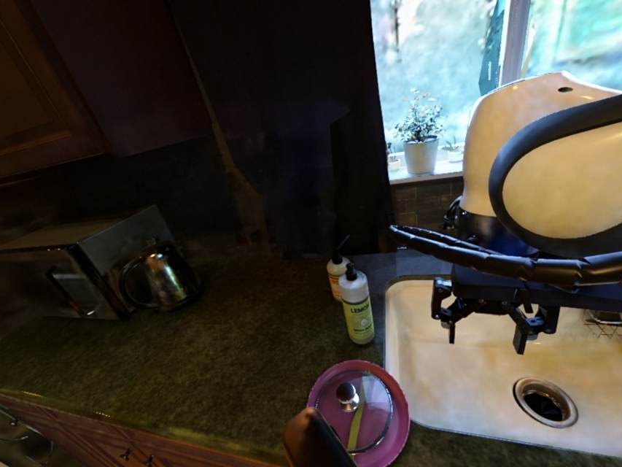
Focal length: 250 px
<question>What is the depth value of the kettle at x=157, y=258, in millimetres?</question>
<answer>791 mm</answer>
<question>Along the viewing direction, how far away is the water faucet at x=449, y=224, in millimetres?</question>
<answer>572 mm</answer>
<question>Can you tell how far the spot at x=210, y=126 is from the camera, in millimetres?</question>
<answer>831 mm</answer>
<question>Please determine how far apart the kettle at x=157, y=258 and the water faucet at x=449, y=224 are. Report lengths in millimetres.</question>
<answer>840 mm</answer>
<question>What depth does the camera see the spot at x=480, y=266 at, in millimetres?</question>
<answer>143 mm</answer>
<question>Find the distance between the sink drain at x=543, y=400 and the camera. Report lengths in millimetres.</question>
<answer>641 mm</answer>
